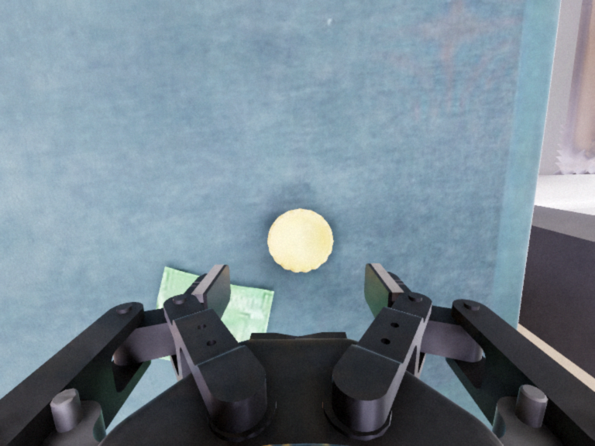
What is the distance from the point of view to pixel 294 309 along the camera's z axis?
227mm

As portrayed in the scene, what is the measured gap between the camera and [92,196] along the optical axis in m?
0.206

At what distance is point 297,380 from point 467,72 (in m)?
0.223

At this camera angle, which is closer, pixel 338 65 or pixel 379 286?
pixel 379 286

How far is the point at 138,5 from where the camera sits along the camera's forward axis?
0.585 ft

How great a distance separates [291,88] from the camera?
0.620 feet

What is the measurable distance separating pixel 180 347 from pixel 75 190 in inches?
7.71

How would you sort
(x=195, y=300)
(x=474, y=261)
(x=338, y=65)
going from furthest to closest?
1. (x=474, y=261)
2. (x=338, y=65)
3. (x=195, y=300)

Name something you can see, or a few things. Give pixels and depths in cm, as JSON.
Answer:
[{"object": "yellow scalloped dome", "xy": [312, 238], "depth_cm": 20.8}]

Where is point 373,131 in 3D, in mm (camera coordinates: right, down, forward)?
(56, -67, 195)

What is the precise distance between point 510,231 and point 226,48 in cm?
25.4

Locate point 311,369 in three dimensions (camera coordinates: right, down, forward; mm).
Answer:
(4, 39, 70)

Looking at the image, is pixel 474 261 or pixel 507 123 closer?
pixel 507 123

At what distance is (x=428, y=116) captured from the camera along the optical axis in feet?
0.632

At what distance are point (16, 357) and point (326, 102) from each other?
345mm

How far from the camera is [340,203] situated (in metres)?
0.207

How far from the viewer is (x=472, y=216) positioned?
0.209 metres

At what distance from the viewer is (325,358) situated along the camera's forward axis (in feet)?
0.244
